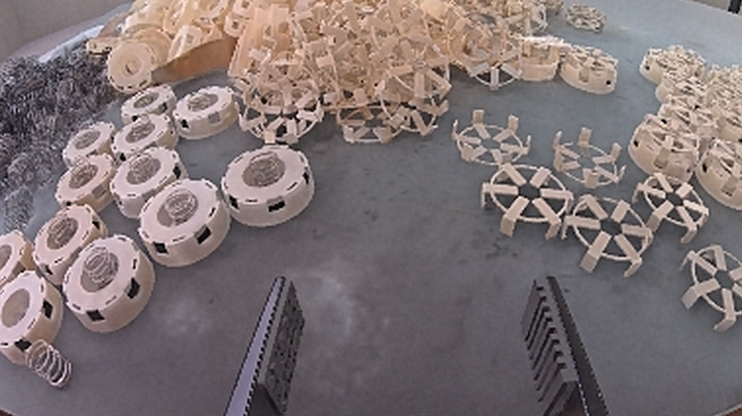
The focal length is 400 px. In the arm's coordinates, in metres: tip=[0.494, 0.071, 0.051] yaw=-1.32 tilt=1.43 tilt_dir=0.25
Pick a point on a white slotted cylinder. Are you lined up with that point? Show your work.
White slotted cylinder: at (293, 167)
Where the gripper would land if it went straight down: (413, 383)
Gap right in the picture ≈ -0.082 m
Gap up in the picture ≈ 0.140 m
Picture right, in the arm's axes = (cos(yaw), sin(yaw)) = (cos(-1.32), sin(-1.32)) = (0.248, -0.969)
Picture up, in the arm's axes = (-sin(yaw), cos(yaw)) = (0.969, 0.248)
Move = gap right × picture right + gap up × picture up = -0.082 × (0.248, -0.969) + 0.140 × (0.969, 0.248) = (0.115, 0.114) m
New position = tip + move = (0.494, 0.071) + (0.115, 0.114) = (0.609, 0.185) m
Length of the move = √(0.115² + 0.114²) = 0.162 m
Lined up (within 0.02 m)? 0.162 ≥ 0.02, so no
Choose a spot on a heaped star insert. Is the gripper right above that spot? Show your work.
Heaped star insert: at (285, 83)
Where the gripper would land if it went straight down: (413, 383)
Gap right in the picture ≈ -0.112 m
Gap up in the picture ≈ 0.241 m
Picture right, in the arm's axes = (cos(yaw), sin(yaw)) = (cos(-1.32), sin(-1.32)) = (0.248, -0.969)
Picture up, in the arm's axes = (-sin(yaw), cos(yaw)) = (0.969, 0.248)
Move = gap right × picture right + gap up × picture up = -0.112 × (0.248, -0.969) + 0.241 × (0.969, 0.248) = (0.206, 0.168) m
New position = tip + move = (0.494, 0.071) + (0.206, 0.168) = (0.700, 0.239) m
Length of the move = √(0.206² + 0.168²) = 0.266 m
Lined up (within 0.02 m)? 0.266 ≥ 0.02, so no
